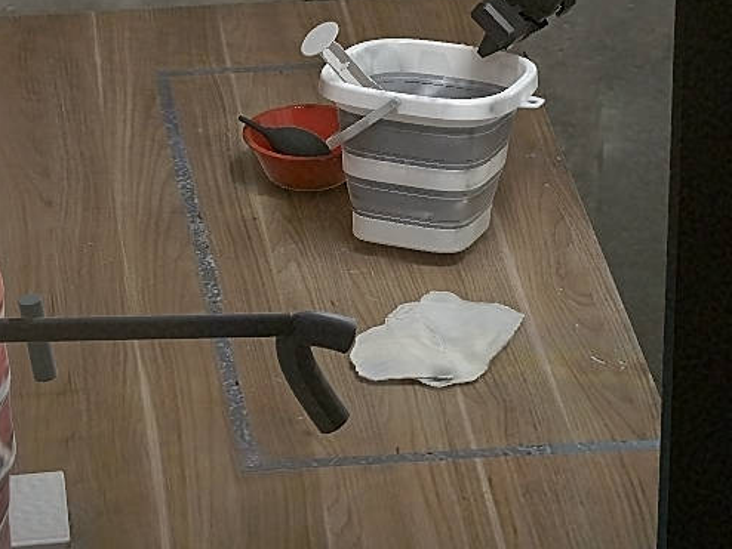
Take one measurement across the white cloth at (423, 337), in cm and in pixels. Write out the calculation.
Real size ≈ 15.9 cm
Opposite edges: (364, 332), (504, 345)
Size in the image = √((504 − 364)² + (345 − 332)²) = 141 px
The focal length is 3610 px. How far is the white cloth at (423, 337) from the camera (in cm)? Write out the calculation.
Depth = focal length × real size ÷ size in the image = 3610 × 15.9 ÷ 141 = 407.1 cm
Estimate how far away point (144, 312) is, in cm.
416.9
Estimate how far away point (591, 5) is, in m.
5.07
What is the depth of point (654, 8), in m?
5.08
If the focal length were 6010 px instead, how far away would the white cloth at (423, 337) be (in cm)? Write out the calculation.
Depth = focal length × real size ÷ size in the image = 6010 × 15.9 ÷ 141 = 677.7 cm
